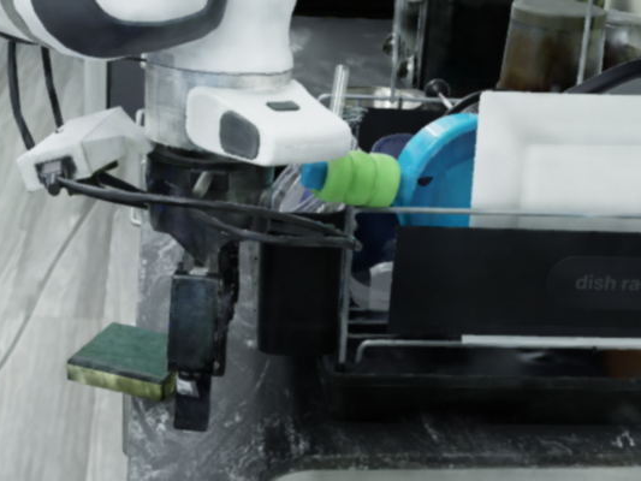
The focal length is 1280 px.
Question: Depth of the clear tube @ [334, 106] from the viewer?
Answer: 96.1 centimetres

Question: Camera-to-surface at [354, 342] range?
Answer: 101.7 centimetres

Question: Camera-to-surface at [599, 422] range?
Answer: 94.0 centimetres

